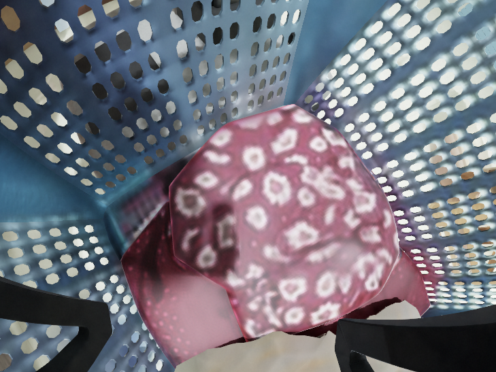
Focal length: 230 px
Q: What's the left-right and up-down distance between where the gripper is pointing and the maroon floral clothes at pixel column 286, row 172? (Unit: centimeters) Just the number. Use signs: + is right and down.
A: [4.3, -9.0]
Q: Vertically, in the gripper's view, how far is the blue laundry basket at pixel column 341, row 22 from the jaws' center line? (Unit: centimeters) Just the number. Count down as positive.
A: -22.3
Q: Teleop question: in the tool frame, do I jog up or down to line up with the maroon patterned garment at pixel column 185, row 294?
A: down
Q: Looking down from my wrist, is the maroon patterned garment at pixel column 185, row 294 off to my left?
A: yep
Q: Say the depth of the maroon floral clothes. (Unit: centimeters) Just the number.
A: 23.6
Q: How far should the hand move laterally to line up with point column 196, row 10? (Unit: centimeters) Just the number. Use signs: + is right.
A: -8.6
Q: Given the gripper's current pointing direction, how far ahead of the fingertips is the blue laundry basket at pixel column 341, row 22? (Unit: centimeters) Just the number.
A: 7.4
